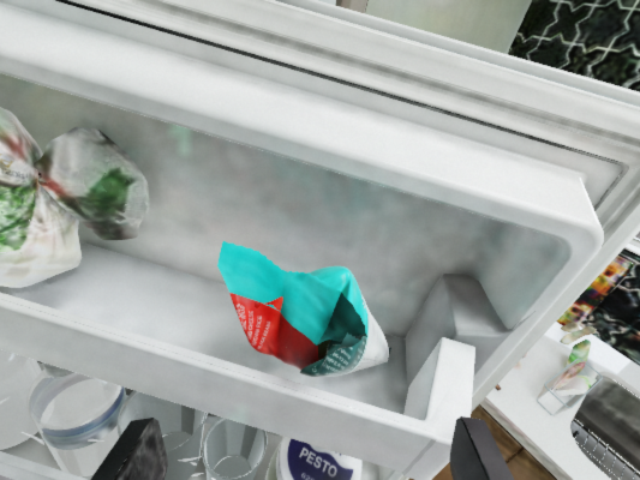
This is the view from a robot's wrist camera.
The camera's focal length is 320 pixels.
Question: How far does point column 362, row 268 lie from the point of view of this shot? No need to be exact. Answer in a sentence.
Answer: Along the camera's viewing axis, point column 362, row 268 is 10 inches out.

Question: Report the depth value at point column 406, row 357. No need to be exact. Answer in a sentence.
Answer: The camera depth at point column 406, row 357 is 11 inches.

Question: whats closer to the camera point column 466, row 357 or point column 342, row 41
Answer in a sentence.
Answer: Between point column 466, row 357 and point column 342, row 41, the one more in the foreground is point column 342, row 41.

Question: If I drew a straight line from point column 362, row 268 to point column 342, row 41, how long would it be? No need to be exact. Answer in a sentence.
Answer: Between point column 362, row 268 and point column 342, row 41, the distance is 6 inches.

